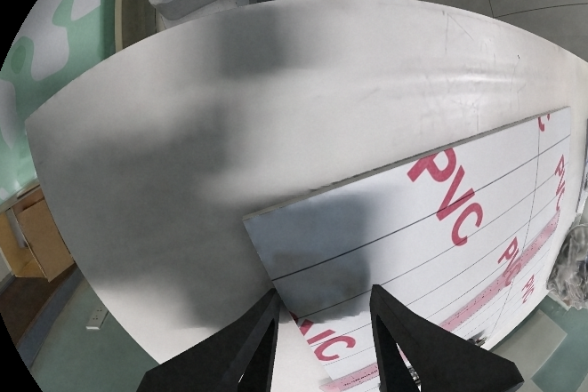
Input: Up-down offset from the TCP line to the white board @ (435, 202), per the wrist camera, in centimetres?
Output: up: 4.2
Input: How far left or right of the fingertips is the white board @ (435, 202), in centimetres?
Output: right: 5.5
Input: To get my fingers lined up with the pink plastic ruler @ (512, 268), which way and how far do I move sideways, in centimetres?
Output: right: 18.0
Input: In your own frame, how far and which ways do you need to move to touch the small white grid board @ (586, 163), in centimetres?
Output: right: 38.7, up: 6.2, forward: 10.3
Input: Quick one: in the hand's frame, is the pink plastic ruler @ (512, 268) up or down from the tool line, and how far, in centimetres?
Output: down: 4.0
